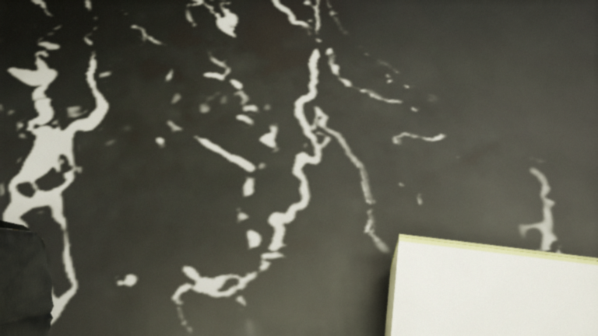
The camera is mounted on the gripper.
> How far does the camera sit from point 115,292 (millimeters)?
174 mm
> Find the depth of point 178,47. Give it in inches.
8 in
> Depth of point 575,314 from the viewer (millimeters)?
149 mm
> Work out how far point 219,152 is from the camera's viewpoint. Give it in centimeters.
19 cm
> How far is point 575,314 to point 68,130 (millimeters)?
135 mm
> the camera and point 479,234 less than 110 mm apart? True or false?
false
